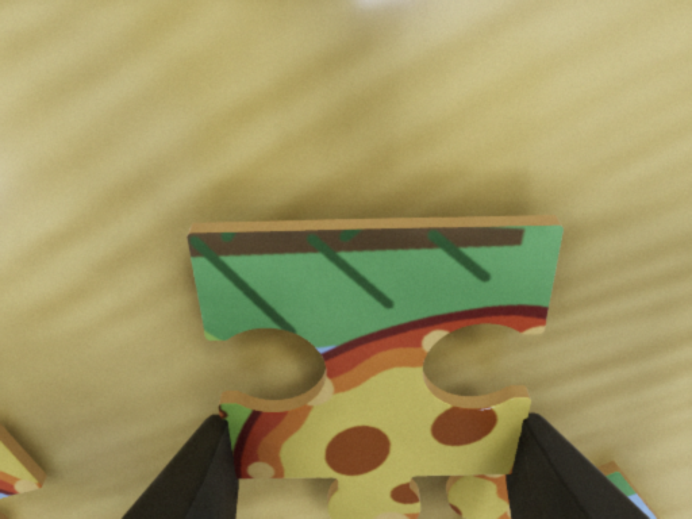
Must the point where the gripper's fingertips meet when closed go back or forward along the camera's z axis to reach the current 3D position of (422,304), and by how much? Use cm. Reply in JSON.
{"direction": "back", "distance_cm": 1.8}

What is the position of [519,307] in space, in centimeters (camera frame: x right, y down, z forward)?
(2.1, 0.6, 7.7)

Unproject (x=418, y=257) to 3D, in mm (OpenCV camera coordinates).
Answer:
(8, 0, 73)

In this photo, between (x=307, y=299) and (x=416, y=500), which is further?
(x=416, y=500)

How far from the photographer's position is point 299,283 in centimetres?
7.5

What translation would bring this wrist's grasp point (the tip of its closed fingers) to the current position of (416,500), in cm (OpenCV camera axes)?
(0.7, 1.0, 0.3)

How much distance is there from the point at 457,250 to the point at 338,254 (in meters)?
0.014

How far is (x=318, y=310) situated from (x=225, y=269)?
0.012m

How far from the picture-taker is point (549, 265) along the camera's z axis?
0.242 feet

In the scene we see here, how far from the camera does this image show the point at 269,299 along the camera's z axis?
0.250 ft

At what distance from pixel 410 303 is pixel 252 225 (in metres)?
0.021

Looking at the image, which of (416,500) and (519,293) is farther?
(416,500)

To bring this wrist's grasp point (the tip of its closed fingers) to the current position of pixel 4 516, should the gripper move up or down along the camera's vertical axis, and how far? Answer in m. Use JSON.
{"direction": "down", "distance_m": 0.022}

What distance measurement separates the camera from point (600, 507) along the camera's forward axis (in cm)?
6.7

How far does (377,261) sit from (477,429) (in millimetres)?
32

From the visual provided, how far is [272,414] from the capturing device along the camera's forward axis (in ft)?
0.285

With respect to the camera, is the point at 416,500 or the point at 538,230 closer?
the point at 538,230

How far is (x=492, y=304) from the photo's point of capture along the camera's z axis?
77 mm

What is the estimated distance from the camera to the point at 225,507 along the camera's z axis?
0.086m

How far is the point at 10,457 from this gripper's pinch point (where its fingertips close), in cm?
6.3

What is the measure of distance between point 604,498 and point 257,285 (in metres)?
0.045

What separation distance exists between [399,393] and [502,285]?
0.021 metres

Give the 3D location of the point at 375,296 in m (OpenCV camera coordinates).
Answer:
(0.003, 0.004, 0.076)

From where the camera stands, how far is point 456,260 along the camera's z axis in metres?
0.073

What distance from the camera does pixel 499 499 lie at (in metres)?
0.114
